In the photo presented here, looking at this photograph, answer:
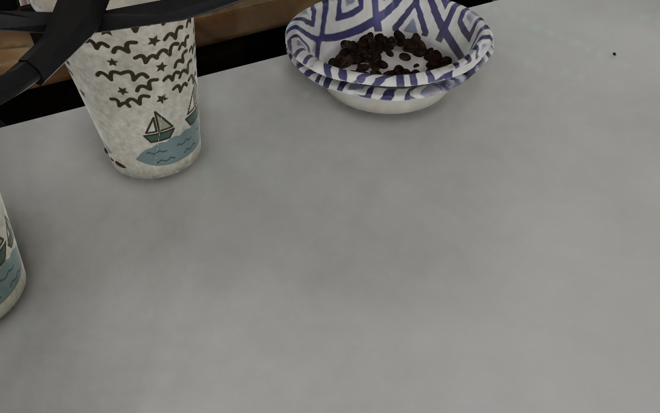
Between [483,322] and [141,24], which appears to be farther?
[483,322]

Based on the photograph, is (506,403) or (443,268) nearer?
(506,403)

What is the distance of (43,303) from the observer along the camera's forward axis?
12.89 inches

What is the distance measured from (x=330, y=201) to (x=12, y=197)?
198 millimetres

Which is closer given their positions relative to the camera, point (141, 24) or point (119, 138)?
point (141, 24)

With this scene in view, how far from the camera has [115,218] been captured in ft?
1.221

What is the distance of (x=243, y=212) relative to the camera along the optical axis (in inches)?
14.75

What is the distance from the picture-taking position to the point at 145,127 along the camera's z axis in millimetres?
365

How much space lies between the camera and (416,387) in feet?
0.946

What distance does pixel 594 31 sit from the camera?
1.749 feet

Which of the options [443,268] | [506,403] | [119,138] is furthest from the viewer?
[119,138]

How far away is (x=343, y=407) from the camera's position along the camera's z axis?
28.2 centimetres

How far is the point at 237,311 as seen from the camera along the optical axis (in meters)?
0.321

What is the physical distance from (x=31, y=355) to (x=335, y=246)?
0.540 feet

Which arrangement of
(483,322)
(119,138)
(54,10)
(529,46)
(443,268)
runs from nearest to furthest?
(54,10) < (483,322) < (443,268) < (119,138) < (529,46)

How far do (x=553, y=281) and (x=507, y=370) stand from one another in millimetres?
65

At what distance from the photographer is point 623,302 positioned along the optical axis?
0.322m

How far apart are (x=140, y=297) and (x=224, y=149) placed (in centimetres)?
12.9

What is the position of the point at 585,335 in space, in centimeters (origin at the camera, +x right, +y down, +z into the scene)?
(12.8, 6.5, 30.7)

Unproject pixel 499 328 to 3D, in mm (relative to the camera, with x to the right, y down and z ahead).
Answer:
(86, 62, 311)

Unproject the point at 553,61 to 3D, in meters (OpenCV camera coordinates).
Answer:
(0.182, -0.118, 0.498)

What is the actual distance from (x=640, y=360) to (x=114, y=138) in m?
0.313

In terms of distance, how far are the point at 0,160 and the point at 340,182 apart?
227 millimetres
